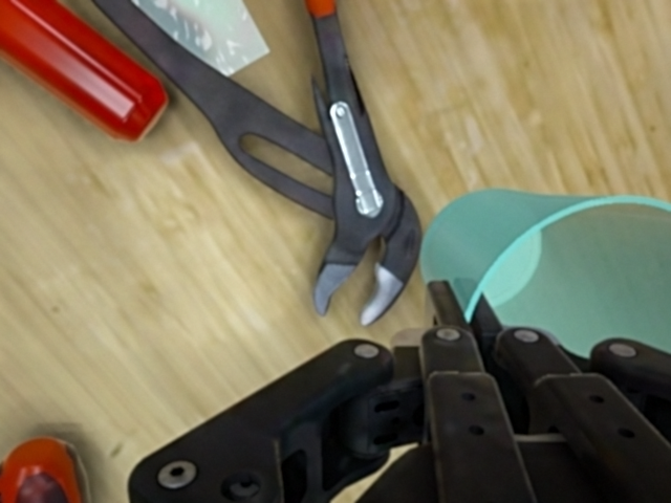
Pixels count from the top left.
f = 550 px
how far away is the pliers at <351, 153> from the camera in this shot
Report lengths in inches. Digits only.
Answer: 7.7
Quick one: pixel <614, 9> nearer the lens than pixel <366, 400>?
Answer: no
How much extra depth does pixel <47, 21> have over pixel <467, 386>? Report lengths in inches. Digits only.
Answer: 2.6
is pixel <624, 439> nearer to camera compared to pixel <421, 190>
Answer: yes
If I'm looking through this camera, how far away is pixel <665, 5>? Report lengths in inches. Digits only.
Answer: 8.3
